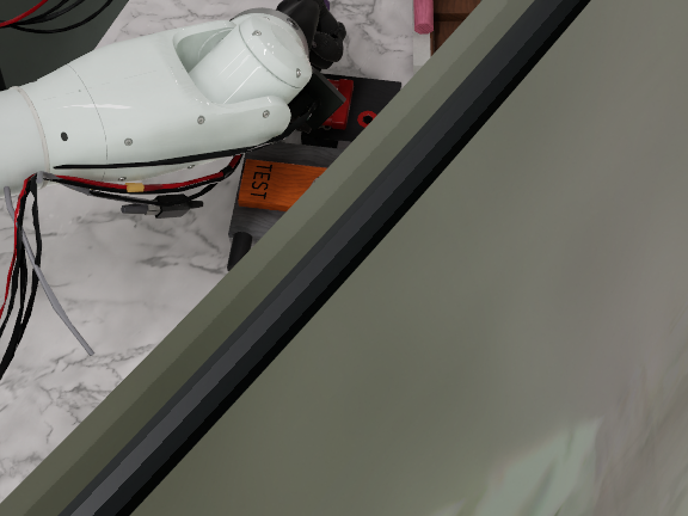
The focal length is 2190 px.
farther item, the surface at [51, 427] vs the surface at [59, 26]: the surface at [59, 26]
the surface at [35, 169] distance from lens: 5.6 feet
the surface at [123, 174] depth value: 5.8 feet
real distance the surface at [124, 303] to the surface at [116, 98]: 1.1 feet
